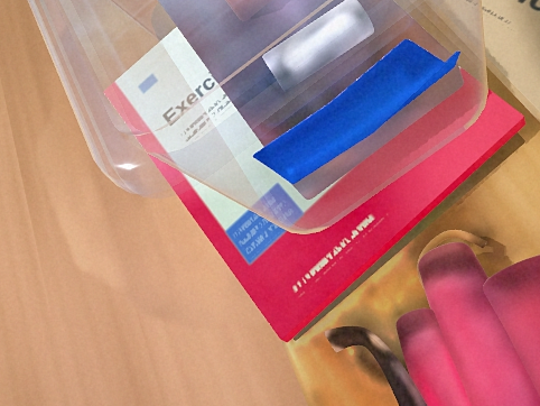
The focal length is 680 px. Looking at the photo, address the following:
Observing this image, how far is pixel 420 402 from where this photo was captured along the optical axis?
12.46 inches

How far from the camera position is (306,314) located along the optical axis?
393 millimetres

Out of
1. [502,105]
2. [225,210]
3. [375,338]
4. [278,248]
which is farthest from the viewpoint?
[225,210]

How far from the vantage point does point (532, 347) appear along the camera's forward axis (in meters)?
0.316

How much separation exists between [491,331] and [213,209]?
19.8 centimetres

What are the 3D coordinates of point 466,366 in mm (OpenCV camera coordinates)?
(94, 78, 326)

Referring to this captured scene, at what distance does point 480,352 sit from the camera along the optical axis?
32.4cm

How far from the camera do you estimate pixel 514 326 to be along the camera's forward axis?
324 mm

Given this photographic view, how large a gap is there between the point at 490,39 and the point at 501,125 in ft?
0.194

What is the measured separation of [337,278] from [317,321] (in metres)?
0.030

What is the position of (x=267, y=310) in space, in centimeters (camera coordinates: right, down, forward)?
(-0.2, 6.3, 40.5)

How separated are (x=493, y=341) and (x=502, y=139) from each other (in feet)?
0.401

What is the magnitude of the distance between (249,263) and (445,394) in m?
0.148

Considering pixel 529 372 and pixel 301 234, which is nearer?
pixel 529 372

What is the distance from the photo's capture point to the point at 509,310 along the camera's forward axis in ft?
1.071

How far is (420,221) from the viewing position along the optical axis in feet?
1.312

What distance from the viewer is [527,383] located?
31.6 centimetres

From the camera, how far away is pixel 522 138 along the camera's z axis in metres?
0.394

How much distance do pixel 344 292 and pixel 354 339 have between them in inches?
1.59

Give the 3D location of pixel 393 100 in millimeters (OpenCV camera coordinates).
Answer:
(51, -42, 280)

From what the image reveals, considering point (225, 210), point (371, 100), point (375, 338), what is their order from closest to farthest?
point (371, 100) < point (375, 338) < point (225, 210)

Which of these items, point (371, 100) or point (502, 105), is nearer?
point (371, 100)

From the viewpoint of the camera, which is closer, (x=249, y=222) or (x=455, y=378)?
(x=455, y=378)
